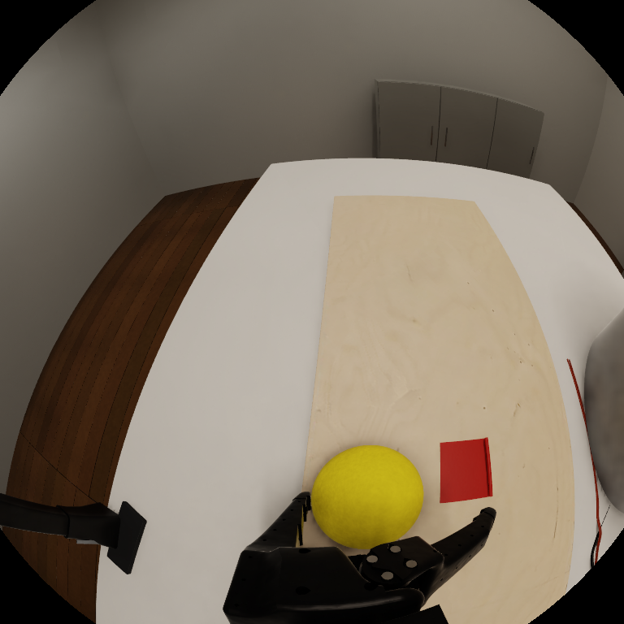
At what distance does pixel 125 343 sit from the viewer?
1.234 meters

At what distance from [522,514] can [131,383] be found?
4.785 ft

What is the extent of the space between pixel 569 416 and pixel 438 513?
172mm

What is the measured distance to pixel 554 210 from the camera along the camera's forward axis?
35.5cm

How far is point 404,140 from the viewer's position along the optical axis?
140.6 centimetres

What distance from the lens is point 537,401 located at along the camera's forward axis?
0.542 ft

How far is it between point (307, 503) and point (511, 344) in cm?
22.9

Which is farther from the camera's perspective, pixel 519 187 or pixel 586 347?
pixel 519 187

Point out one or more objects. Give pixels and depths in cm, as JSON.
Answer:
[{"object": "yellow ball", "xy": [352, 498], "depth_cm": 12.9}, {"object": "red square", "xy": [474, 468], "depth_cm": 14.8}]

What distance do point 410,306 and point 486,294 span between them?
9.5 centimetres

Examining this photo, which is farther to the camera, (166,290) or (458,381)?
(166,290)

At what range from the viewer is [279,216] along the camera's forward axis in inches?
15.96

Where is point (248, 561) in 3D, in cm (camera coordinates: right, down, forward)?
(-2.4, 9.5, 6.5)

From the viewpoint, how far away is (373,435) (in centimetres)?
18.2

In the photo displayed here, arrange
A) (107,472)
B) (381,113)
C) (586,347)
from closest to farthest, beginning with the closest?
(586,347) < (107,472) < (381,113)

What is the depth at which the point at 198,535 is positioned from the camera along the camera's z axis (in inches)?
5.88

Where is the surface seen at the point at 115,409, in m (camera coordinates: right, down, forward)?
(-0.978, 0.488, 0.983)

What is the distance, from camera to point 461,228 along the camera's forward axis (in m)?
0.317
